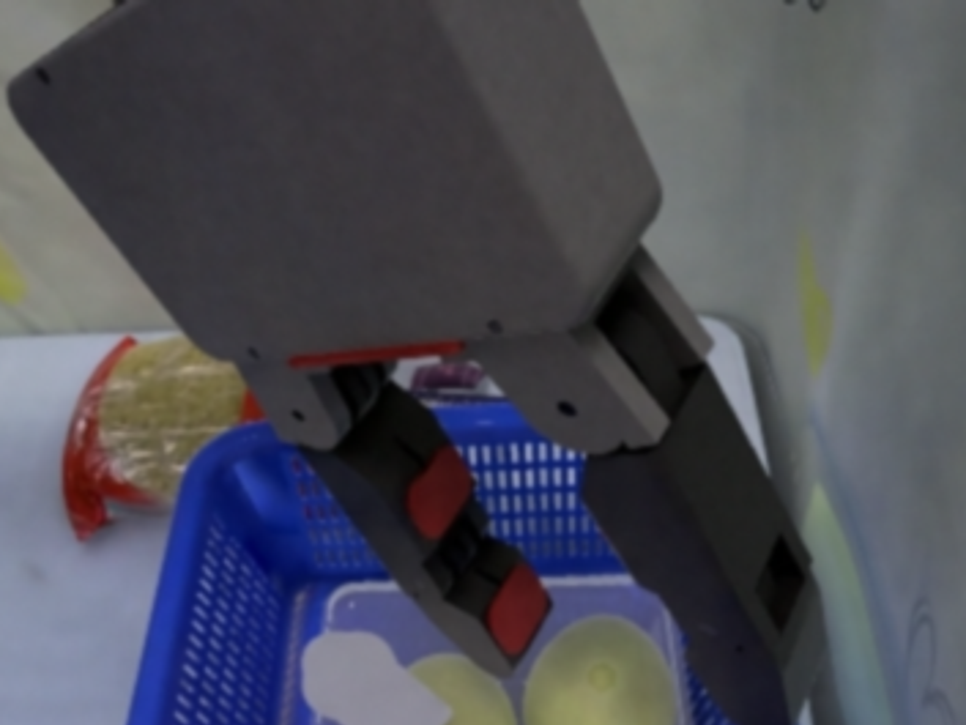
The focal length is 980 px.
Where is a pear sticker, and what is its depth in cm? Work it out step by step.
Pixel: (337, 666)
Edge pixels: (339, 723), (396, 662)
Span in pixels = √((396 - 339)² + (723 - 662)²) = 83 px
True span ≈ 3.6 cm
Depth = focal length × true span / span in pixels = 980 × 3.6 / 83 = 42.5 cm
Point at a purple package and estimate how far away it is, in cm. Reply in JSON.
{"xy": [428, 378], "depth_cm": 66.0}
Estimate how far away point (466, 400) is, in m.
0.643
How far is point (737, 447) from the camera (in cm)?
29.1
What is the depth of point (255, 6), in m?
0.220
